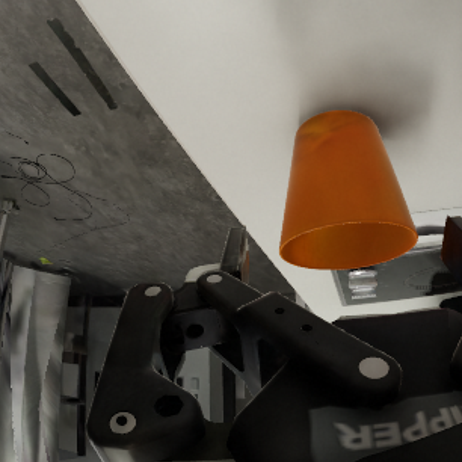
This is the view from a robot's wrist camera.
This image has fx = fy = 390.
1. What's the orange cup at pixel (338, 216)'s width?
approx. 2.5 inches
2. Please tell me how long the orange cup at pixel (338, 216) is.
approx. 4.0 inches
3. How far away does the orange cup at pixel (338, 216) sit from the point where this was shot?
approx. 7.2 inches
